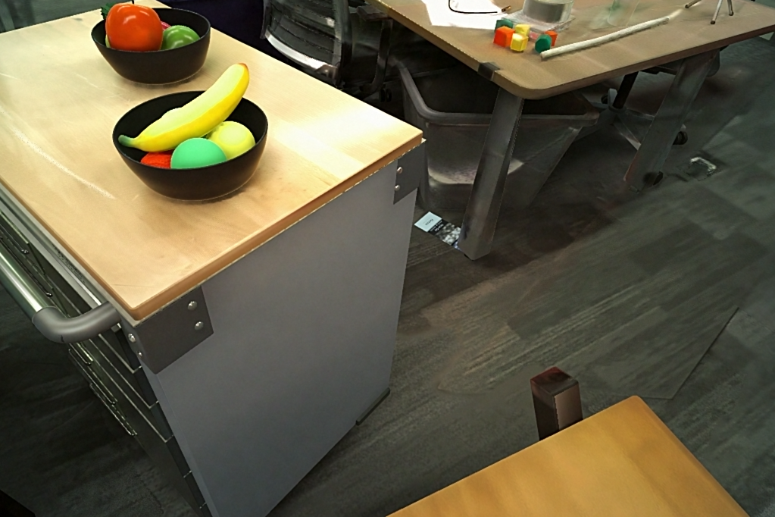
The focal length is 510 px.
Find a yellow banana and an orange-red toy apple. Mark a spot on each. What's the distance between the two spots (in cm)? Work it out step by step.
Yellow banana: at (176, 130), depth ≈ 55.7 cm
Orange-red toy apple: at (136, 22), depth ≈ 70.5 cm
Difference across the image ≈ 21.3 cm
Depth difference = 70.5 − 55.7 = 14.8 cm
Straight-line distance = √(difference across the image² + depth difference²) = √(21.3² + 14.8²) = 25.9 cm
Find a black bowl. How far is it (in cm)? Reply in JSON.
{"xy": [189, 54], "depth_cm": 75.1}
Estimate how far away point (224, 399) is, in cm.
67.9
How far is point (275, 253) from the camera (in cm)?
60.3
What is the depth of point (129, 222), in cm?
56.2
